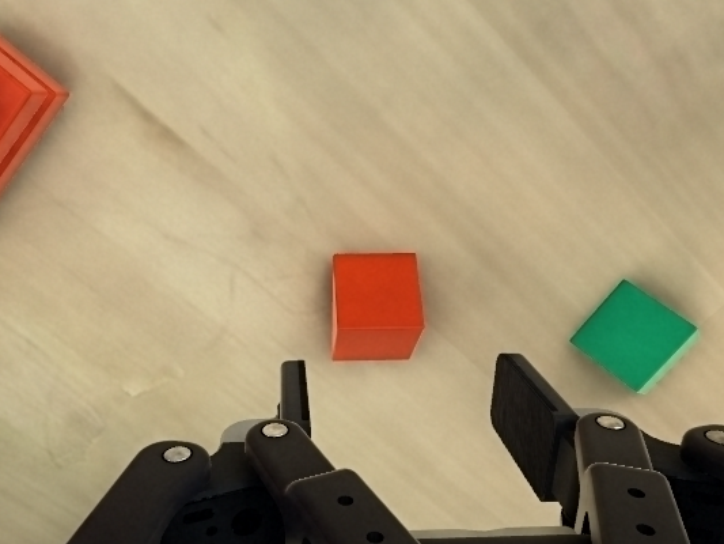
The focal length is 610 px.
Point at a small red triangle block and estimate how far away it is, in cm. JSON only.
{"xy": [378, 301], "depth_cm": 20.8}
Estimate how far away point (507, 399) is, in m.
0.158
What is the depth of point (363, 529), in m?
0.087
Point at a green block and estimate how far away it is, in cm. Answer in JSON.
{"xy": [618, 332], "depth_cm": 22.2}
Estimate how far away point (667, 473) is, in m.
0.116
